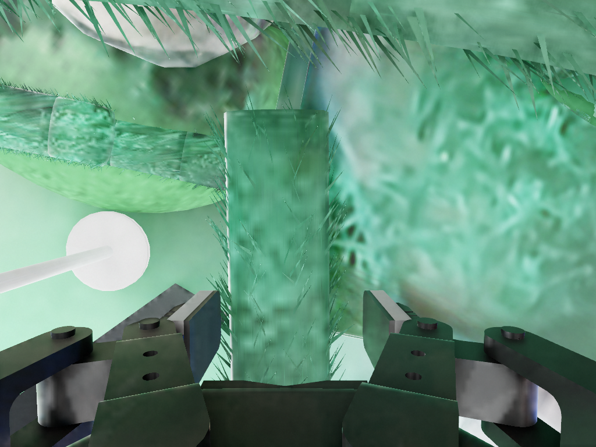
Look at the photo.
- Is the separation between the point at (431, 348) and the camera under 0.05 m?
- No.
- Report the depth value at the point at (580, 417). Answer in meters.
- 0.063 m.
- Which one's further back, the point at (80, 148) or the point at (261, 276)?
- The point at (80, 148).
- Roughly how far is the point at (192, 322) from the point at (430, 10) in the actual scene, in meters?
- 0.107 m.
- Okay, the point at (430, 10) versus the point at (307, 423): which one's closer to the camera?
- The point at (307, 423).
